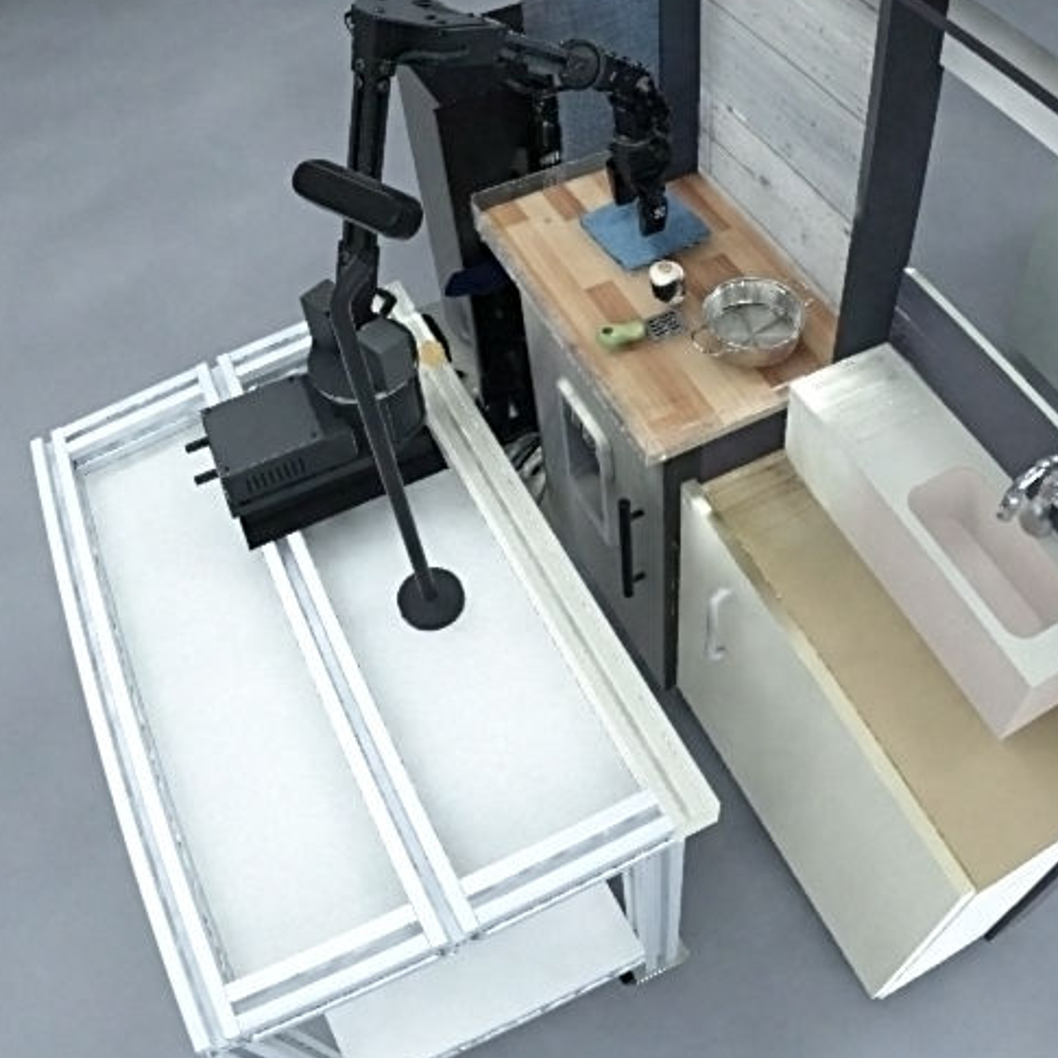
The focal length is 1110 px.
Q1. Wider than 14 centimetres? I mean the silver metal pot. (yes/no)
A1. no

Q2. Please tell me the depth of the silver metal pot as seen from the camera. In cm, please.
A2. 102.5 centimetres

